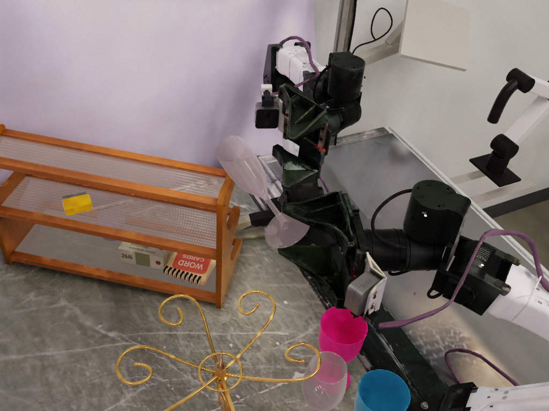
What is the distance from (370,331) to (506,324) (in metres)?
0.300

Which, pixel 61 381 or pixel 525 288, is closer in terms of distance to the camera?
pixel 525 288

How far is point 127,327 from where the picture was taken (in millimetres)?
1155

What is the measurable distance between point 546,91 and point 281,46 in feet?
2.385

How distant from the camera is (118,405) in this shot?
1.030 metres

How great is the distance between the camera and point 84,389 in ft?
3.436

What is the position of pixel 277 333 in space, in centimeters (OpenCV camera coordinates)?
(0.7, 26.1, 117.2)

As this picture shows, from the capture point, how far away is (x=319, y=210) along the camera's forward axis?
2.479ft

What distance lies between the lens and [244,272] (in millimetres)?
1290

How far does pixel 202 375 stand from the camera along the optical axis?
3.566ft

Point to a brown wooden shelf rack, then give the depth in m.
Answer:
[202, 226], 1.168 m

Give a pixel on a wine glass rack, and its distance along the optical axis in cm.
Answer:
(219, 377), 73.8 cm

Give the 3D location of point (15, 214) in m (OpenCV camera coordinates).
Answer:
(-0.515, 0.019, 1.145)

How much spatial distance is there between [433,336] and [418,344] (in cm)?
4.2

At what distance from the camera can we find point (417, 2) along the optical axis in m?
1.469

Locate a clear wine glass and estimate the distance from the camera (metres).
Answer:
(230,158), 0.892 metres

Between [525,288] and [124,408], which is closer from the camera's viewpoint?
[525,288]

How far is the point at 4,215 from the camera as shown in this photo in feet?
3.774

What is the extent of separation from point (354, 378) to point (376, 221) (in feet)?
1.505

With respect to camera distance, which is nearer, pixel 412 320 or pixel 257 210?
pixel 412 320
